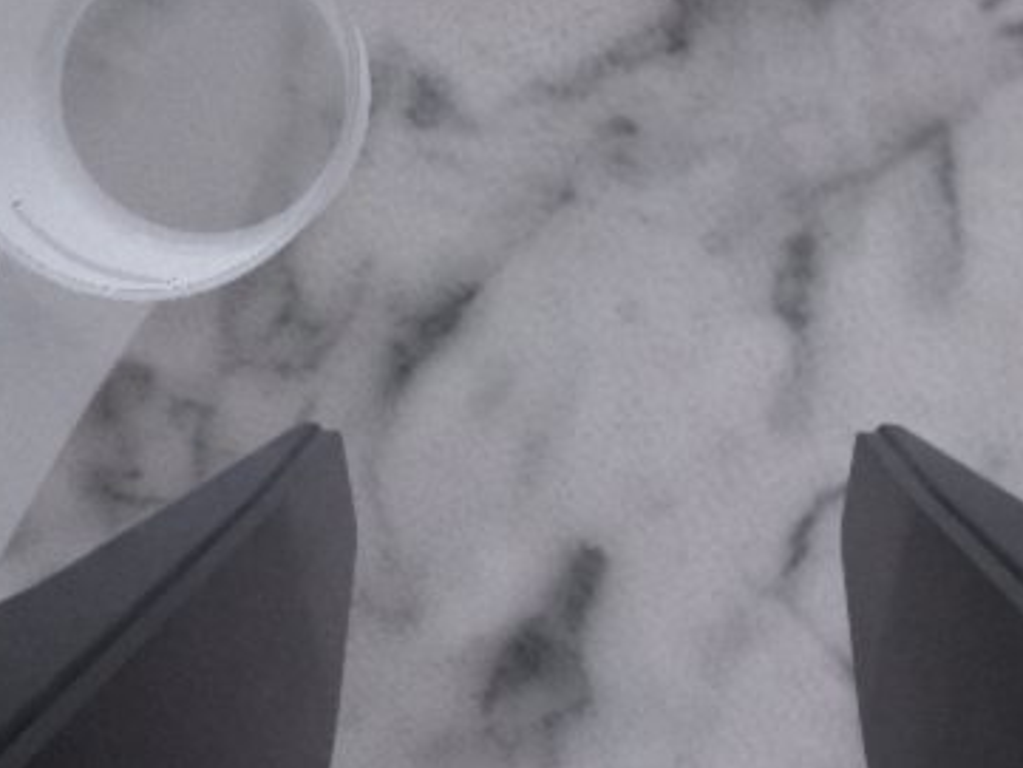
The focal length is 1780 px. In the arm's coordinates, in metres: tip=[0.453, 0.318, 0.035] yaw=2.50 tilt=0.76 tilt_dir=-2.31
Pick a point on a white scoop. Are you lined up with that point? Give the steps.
White scoop: pixel (171, 94)
Going straight down, the gripper lands at: (506, 289)
Offset right in the picture: about -0.045 m
Offset up in the picture: about 0.026 m
Picture right, in the arm's axes = (cos(yaw), sin(yaw)) = (cos(2.50), sin(2.50)) = (-0.801, 0.598)
Picture up, in the arm's axes = (-sin(yaw), cos(yaw)) = (-0.598, -0.801)
Move = offset right * picture right + offset up * picture up = -0.045 * (-0.801, 0.598) + 0.026 * (-0.598, -0.801) = (0.020, -0.048) m
Goal = tip + move = (0.453, 0.318) + (0.020, -0.048) = (0.473, 0.270) m
Length of the move = sqrt(0.020^2 + (-0.048)^2) = 0.052 m
Lined up (within 0.02 m)? 0.052 >= 0.02, so no
